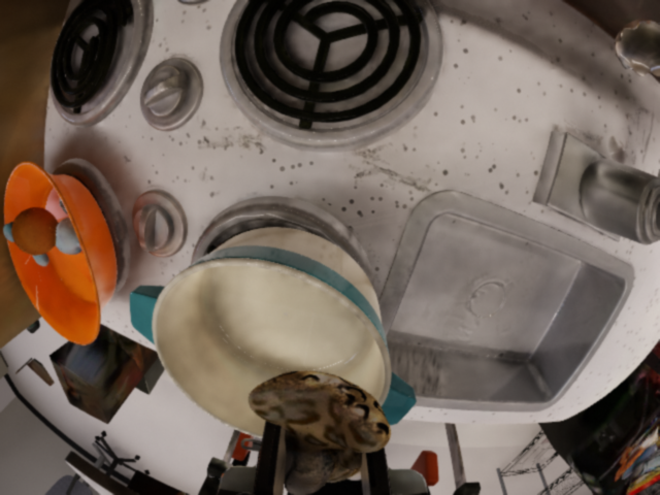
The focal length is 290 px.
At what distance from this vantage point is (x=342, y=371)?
18.6 cm

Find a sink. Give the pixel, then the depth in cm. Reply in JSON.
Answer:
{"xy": [476, 311], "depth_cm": 26.5}

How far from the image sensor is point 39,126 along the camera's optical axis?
0.532ft

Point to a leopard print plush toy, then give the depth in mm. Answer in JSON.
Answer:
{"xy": [331, 437], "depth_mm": 83}

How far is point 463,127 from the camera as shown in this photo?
14.9 centimetres

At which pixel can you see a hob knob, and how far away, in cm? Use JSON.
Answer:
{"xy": [172, 92], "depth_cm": 14.4}

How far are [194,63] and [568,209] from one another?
26.3cm

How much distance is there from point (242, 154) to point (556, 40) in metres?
0.230

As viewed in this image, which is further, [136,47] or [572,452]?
[572,452]

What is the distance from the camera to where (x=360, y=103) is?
14.6 centimetres

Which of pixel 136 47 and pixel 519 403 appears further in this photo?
pixel 519 403

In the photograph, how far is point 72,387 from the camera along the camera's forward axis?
44.4cm

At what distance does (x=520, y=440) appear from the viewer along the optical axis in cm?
107.9

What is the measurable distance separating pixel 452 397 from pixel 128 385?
2.534ft

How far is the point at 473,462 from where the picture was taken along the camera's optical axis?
116.1 cm

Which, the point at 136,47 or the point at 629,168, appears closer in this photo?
the point at 629,168

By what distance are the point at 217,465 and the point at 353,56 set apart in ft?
1.109

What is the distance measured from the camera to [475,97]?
0.141 meters

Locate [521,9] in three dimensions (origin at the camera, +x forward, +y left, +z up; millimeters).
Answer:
(112, -126, 156)

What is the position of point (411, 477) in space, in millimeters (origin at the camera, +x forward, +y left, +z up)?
(70, -27, -75)
